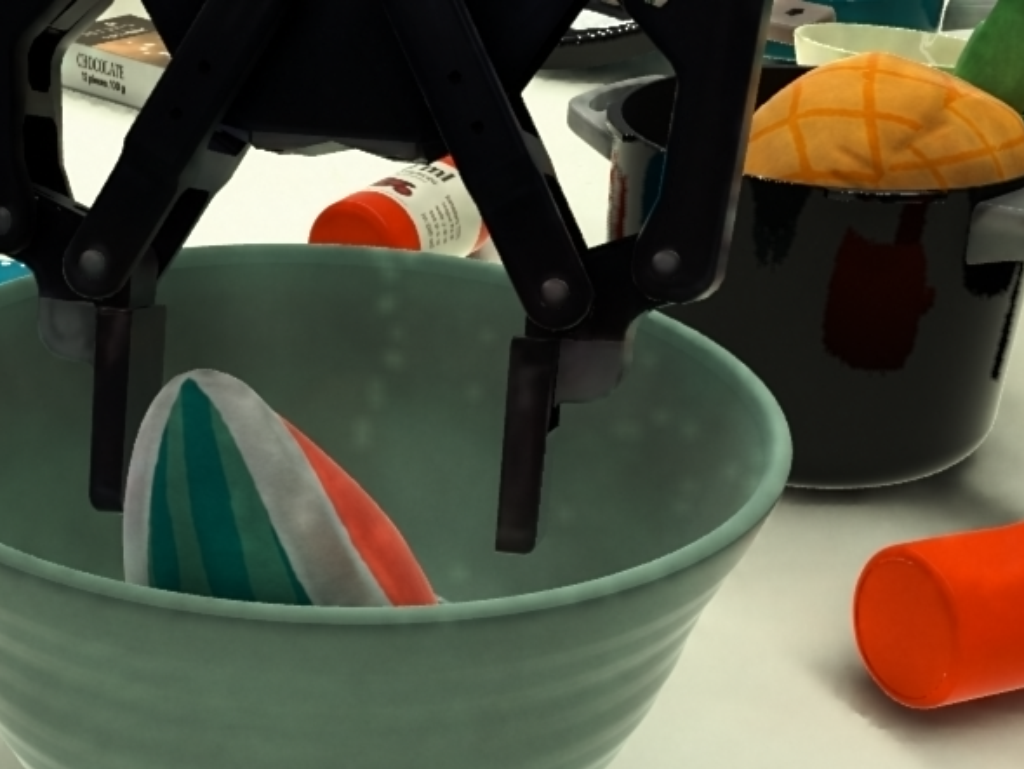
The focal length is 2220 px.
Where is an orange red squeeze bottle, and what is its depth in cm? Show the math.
Pixel: (972, 608)
Edges: (983, 528), (1013, 688)
Span in the image = √((1013 − 983)² + (688 − 528)²) = 163 px
Real span ≈ 3.6 cm
Depth = focal length × real span / span in the image = 2220 × 3.6 / 163 = 49.0 cm
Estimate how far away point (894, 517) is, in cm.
56.8
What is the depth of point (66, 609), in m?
0.342
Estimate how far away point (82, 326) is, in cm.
40.0
